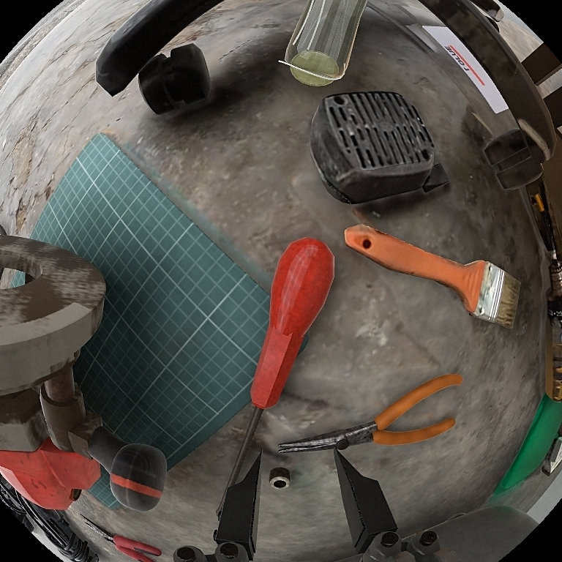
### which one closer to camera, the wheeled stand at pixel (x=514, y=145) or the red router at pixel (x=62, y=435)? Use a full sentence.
Comparing the wheeled stand at pixel (x=514, y=145) with the red router at pixel (x=62, y=435), the nearer to the camera is the red router.

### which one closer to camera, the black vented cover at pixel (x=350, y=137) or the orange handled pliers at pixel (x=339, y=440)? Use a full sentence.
Comparing the black vented cover at pixel (x=350, y=137) with the orange handled pliers at pixel (x=339, y=440), the nearer to the camera is the black vented cover.

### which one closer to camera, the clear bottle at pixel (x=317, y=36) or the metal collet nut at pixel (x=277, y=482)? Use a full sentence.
Comparing the clear bottle at pixel (x=317, y=36) with the metal collet nut at pixel (x=277, y=482), the nearer to the camera is the clear bottle.

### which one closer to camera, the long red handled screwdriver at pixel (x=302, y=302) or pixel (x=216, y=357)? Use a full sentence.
Comparing the long red handled screwdriver at pixel (x=302, y=302) with pixel (x=216, y=357), the nearer to the camera is the long red handled screwdriver at pixel (x=302, y=302).

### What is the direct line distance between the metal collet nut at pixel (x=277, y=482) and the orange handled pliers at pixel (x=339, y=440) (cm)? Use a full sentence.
As the crow flies, the metal collet nut at pixel (x=277, y=482) to the orange handled pliers at pixel (x=339, y=440) is 7.3 centimetres.

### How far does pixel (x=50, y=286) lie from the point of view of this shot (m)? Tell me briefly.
The depth of pixel (x=50, y=286) is 0.097 metres.

